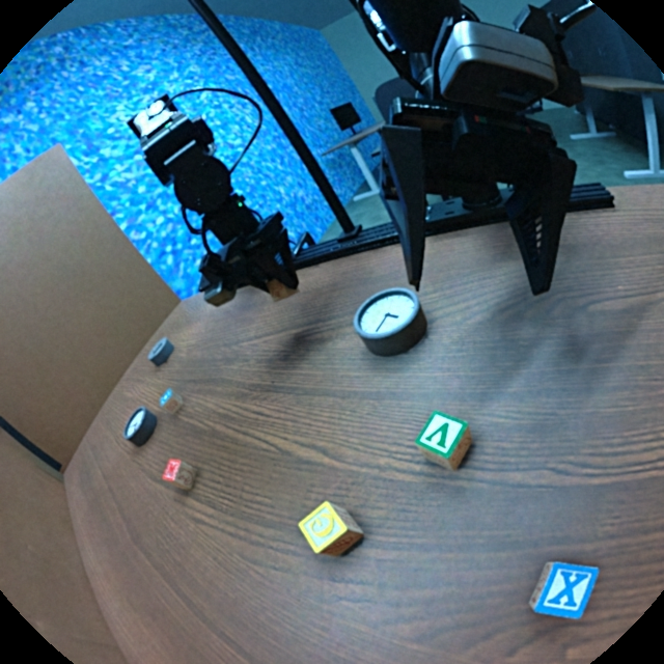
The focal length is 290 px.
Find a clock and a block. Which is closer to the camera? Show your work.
Clock: pixel (399, 312), depth ≈ 30.0 cm
Block: pixel (440, 447), depth ≈ 17.6 cm
Comparison: 17.6 < 30.0
Closer: block
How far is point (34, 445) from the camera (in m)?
0.518
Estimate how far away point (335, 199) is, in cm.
48.9
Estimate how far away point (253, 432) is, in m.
0.322
